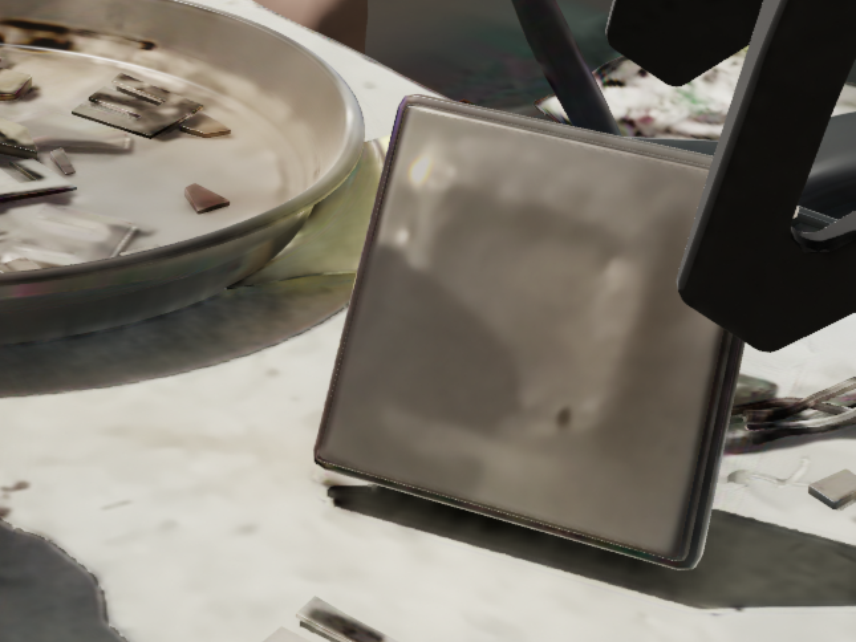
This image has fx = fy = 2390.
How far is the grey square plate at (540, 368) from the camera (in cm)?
50.1
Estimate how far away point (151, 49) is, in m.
0.76
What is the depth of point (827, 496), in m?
0.53
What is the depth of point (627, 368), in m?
0.49
